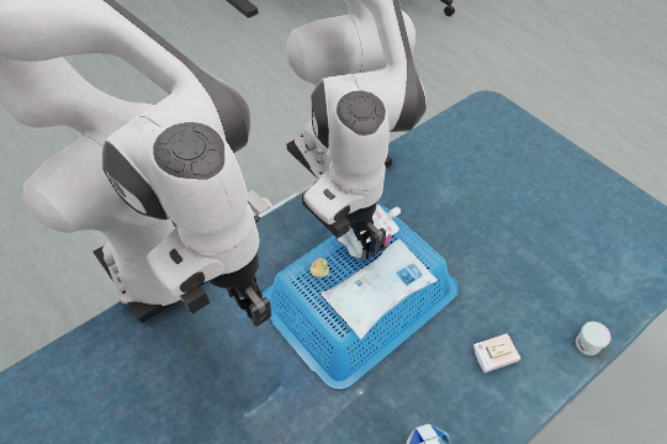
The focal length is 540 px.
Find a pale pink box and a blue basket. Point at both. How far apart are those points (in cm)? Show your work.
Pale pink box: pixel (486, 364), depth ≈ 102.8 cm
Blue basket: pixel (338, 369), depth ≈ 99.4 cm
Gap in the image plane ≈ 27.8 cm
Depth gap = 102.8 - 99.4 = 3.4 cm
Total distance = √(gap in the image plane² + depth gap²) = √(27.8² + 3.4²) = 28.0 cm
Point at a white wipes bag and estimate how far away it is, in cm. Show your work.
Location: (393, 276)
Opposite edges: (364, 267), (394, 306)
Span in the image = √((394 - 364)² + (306 - 267)²) = 49 px
Physical span ≈ 9.4 cm
Depth = focal length × physical span / span in the image = 540 × 9.4 / 49 = 103.6 cm
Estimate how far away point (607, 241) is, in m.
1.234
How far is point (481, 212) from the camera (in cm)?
126.9
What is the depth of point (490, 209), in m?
1.277
